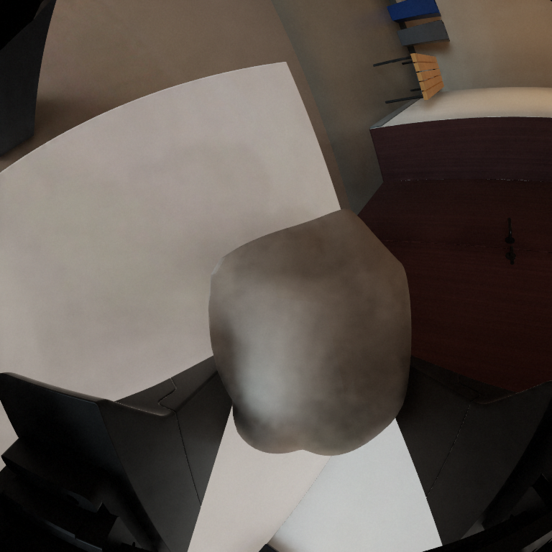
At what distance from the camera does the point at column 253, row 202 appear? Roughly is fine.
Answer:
That's 18 cm.
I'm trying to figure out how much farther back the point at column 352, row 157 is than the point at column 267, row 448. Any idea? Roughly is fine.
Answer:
About 170 cm further away.
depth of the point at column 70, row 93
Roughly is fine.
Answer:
About 57 cm.
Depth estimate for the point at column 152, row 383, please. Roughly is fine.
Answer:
It's 14 cm away.
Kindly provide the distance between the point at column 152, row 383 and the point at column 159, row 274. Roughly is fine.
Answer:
Close to 6 cm.
